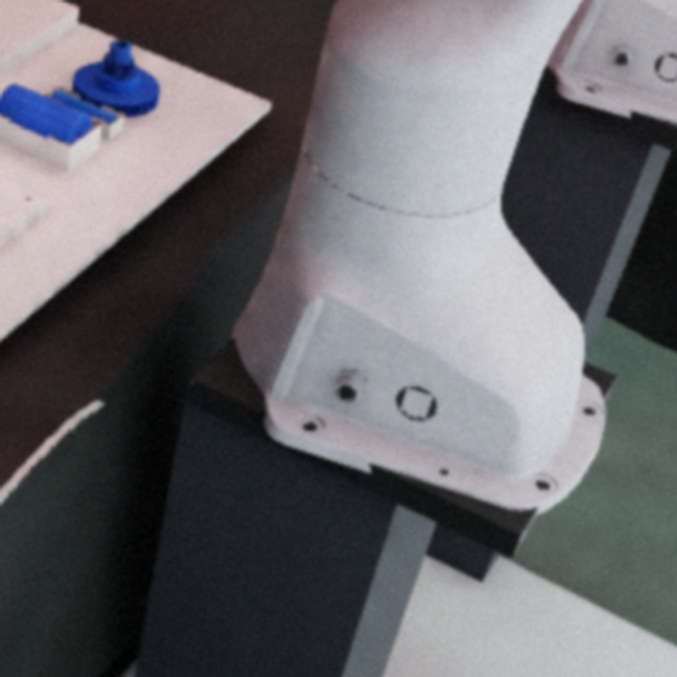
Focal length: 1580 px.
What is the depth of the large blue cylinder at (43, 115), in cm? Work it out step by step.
Real size ≈ 6.2 cm
Opposite edges: (0, 97), (85, 133)
Apparent size = sqrt((85 - 0)^2 + (133 - 97)^2) = 92 px
Depth = focal length * real size / apparent size = 1580 * 6.2 / 92 = 106.5 cm
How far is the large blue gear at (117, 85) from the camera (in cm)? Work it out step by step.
Real size ≈ 6.4 cm
Opposite edges: (77, 69), (158, 102)
Apparent size = sqrt((158 - 77)^2 + (102 - 69)^2) = 87 px
Depth = focal length * real size / apparent size = 1580 * 6.4 / 87 = 116.2 cm
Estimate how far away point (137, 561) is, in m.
1.129
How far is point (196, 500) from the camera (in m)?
0.975
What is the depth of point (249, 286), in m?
1.153
